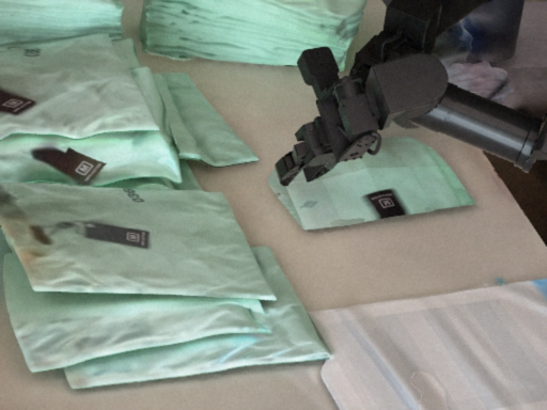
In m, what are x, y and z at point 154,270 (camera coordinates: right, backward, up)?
(-0.172, -2.765, -0.095)

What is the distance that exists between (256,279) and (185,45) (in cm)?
74.4

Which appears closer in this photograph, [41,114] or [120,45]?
[41,114]

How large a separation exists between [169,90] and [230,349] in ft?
2.364

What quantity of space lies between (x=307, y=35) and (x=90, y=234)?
0.754 m

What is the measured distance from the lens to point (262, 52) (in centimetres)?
342.4

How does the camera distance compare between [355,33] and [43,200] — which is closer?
[43,200]

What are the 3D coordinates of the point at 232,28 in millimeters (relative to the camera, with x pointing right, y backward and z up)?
(-73, -3399, 314)

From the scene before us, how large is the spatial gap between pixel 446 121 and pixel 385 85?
11.1cm

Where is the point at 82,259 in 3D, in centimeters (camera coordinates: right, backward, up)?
(-27.3, -274.6, -7.9)

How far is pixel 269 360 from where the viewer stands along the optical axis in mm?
2694

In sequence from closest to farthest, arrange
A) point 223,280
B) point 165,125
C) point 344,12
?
point 223,280 → point 165,125 → point 344,12

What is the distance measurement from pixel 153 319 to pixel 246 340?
0.137 m

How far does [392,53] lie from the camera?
3318mm

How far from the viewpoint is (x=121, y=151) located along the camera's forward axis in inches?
117.20

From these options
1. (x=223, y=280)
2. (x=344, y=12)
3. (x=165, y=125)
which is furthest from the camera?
(x=344, y=12)

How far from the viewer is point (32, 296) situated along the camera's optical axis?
8.954 feet

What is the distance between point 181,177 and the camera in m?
2.994

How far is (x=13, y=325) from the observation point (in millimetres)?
2669

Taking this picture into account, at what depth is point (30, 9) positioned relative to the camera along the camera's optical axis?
3152mm

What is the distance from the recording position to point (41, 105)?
2963 mm

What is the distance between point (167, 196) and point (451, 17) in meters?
0.736
